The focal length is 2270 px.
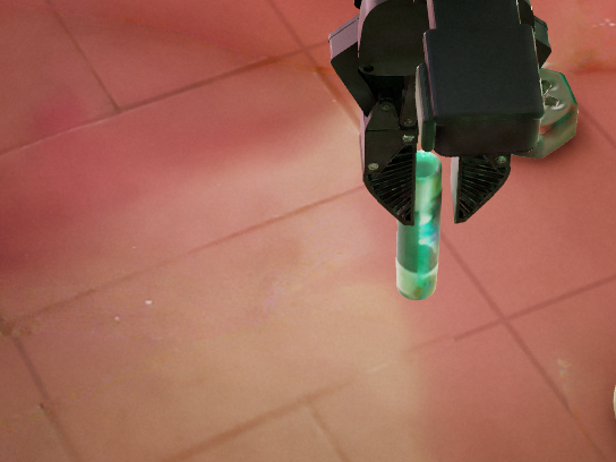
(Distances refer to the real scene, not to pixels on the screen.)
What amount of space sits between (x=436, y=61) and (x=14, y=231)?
1.466 ft

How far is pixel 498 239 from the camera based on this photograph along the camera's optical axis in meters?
1.26

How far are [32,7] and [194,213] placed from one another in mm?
205

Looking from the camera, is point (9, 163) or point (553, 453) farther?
point (9, 163)

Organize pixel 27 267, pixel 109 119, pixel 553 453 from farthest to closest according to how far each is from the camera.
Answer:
pixel 109 119, pixel 27 267, pixel 553 453

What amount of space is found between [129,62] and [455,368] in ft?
0.99

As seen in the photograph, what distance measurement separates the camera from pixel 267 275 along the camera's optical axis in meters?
1.24

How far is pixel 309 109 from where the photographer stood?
1.33 m

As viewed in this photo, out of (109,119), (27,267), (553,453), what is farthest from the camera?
(109,119)

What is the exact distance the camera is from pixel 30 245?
1.26 metres

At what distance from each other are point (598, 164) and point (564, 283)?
0.313 feet

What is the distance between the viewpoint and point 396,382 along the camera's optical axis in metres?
1.19

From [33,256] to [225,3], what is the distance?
0.768 ft

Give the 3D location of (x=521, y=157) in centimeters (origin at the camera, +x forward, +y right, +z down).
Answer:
(130.2, 12.2, -4.2)

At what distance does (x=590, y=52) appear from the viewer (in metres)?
1.36

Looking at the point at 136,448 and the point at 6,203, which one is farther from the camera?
the point at 6,203

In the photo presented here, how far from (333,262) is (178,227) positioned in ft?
0.30

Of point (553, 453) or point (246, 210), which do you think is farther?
point (246, 210)

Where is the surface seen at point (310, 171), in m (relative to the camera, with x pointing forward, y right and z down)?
(1.295, 0.002, -0.034)

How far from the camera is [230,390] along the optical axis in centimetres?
118.4

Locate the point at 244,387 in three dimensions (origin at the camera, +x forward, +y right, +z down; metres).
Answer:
(1.185, -0.033, 0.082)

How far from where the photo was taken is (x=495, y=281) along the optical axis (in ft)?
4.06

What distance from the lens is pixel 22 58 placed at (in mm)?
1361
